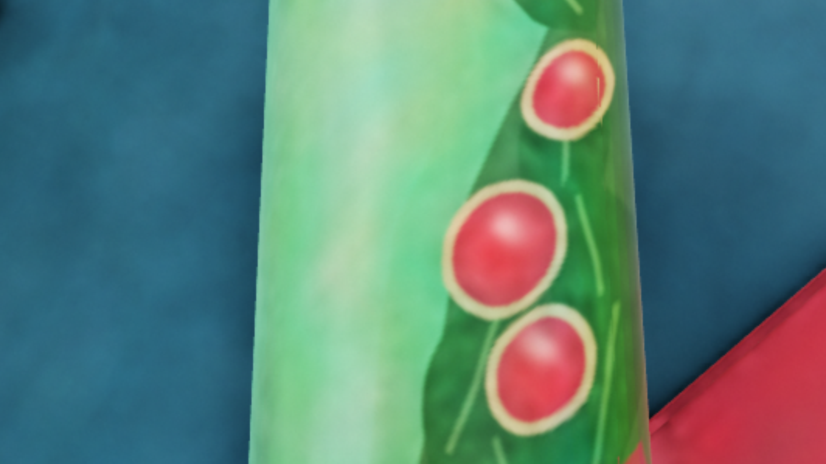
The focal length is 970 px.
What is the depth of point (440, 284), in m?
0.14
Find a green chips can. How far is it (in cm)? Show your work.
Pixel: (483, 107)
Edge pixels: (254, 336), (642, 316)
Size in the image = √((642 − 254)² + (336 − 316)²) = 389 px
Real size ≈ 6.1 cm
Depth = focal length × real size / size in the image = 970 × 6.1 / 389 = 15.2 cm
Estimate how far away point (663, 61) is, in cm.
21.5
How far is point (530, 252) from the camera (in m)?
0.14
